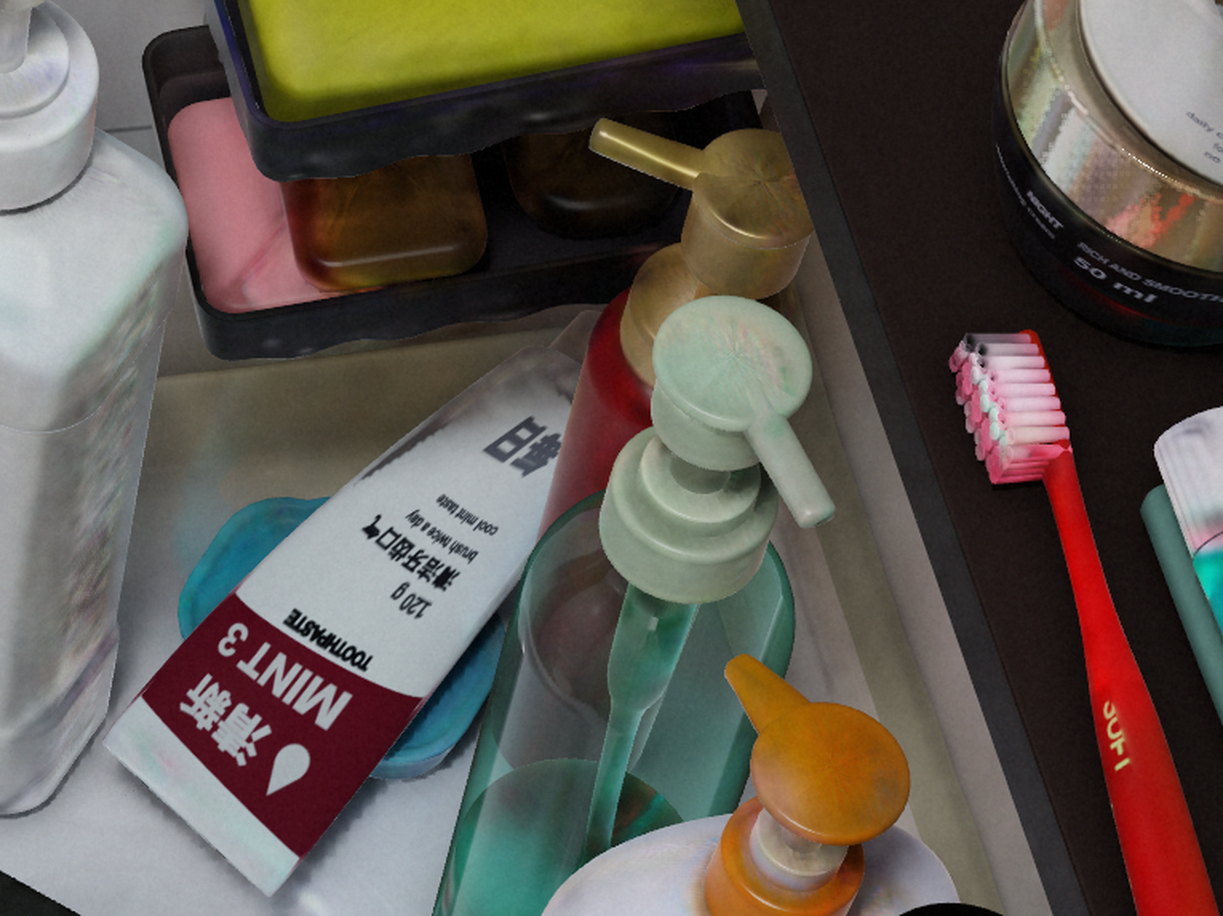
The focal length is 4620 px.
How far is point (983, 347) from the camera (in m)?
0.789
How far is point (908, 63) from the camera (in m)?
0.838
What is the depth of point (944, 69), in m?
0.839
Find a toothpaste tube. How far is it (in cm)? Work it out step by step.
Location: (347, 669)
Endpoints: (184, 821), (560, 351)
Apparent size = √((560 - 184)² + (821 - 351)²) = 602 px
Actual size ≈ 15.2 cm
Distance = focal length × actual size / apparent size = 4620 × 15.2 / 602 = 116.7 cm
